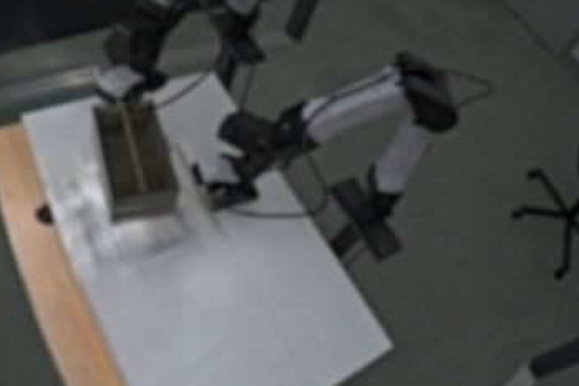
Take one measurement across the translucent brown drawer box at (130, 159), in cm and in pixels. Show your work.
True size ~ 14.7 cm
Edge pixels: (98, 166), (172, 151)
Size in pixels = sqrt((172 - 98)**2 + (166 - 151)**2) = 76 px
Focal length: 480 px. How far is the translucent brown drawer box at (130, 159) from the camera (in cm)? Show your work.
Distance from the camera = focal length * true size / size in pixels = 480 * 14.7 / 76 = 92.8 cm
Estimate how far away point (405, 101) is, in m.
0.72
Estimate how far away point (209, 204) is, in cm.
97.6
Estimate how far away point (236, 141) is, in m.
0.84
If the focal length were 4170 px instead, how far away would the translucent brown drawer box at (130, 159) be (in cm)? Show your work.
Distance from the camera = focal length * true size / size in pixels = 4170 * 14.7 / 76 = 806.6 cm
